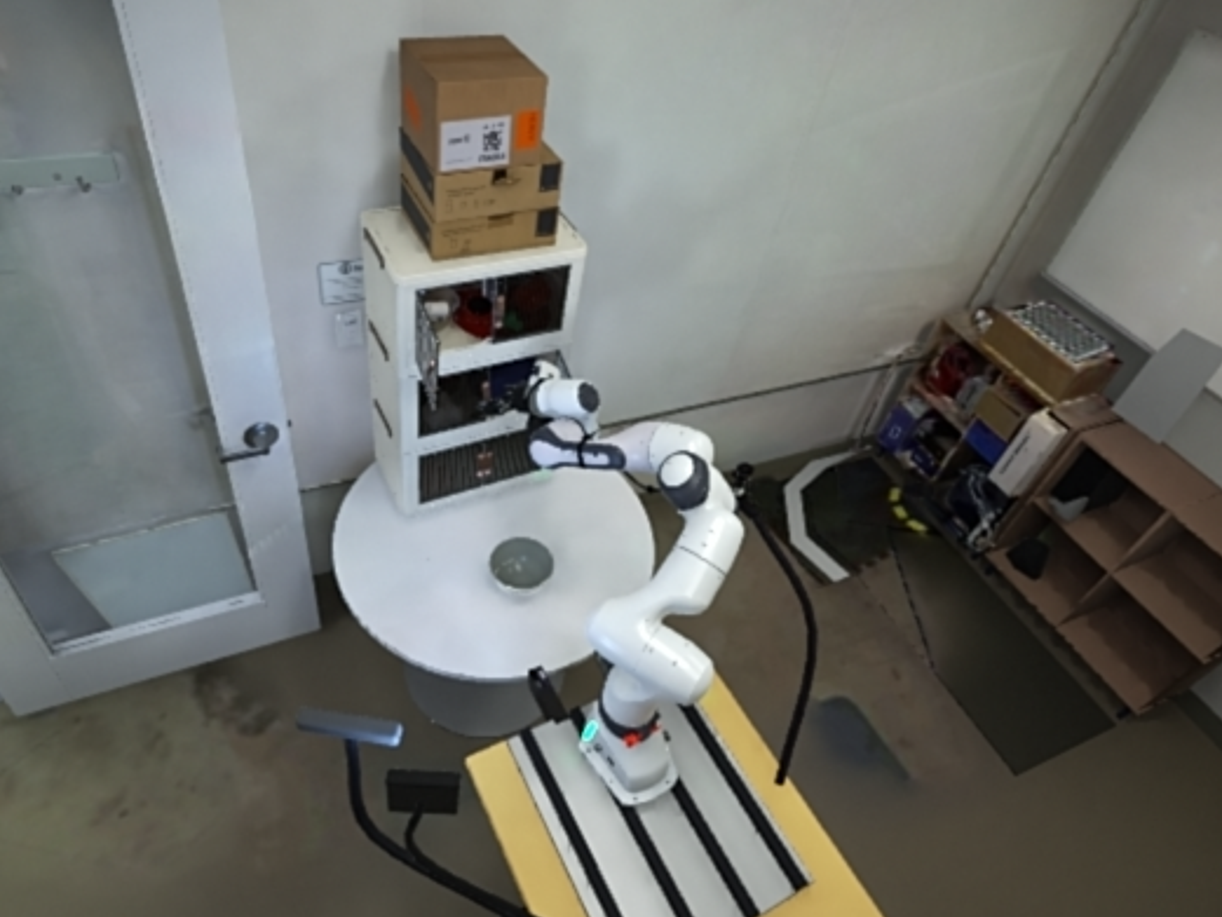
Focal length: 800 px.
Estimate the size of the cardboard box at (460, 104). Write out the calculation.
Physical span ≈ 32.4 cm
Opposite edges: (401, 107), (546, 101)
Apparent span = √((546 - 401)² + (107 - 101)²) = 145 px
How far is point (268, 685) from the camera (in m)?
2.65
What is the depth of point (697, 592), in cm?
146.9
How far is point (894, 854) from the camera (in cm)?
251.3
